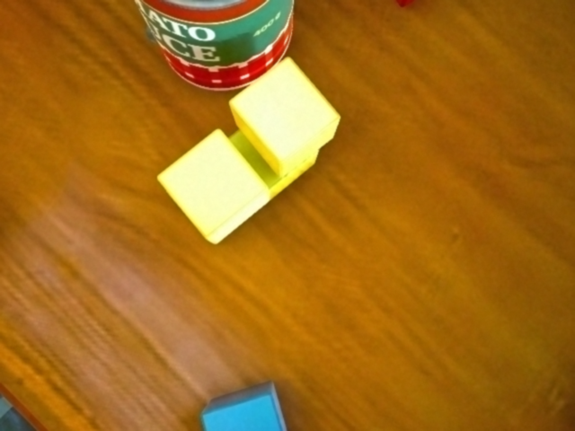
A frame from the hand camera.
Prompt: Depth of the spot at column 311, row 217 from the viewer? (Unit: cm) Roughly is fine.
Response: ~26 centimeters

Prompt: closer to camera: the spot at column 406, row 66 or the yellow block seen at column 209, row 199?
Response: the yellow block seen at column 209, row 199

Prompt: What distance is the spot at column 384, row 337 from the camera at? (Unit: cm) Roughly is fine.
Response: ~25 centimeters

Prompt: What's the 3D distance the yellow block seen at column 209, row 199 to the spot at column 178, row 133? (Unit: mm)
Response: ~74 millimeters

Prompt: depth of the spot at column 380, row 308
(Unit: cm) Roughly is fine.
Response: ~25 centimeters

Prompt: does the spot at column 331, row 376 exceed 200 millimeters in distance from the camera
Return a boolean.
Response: true

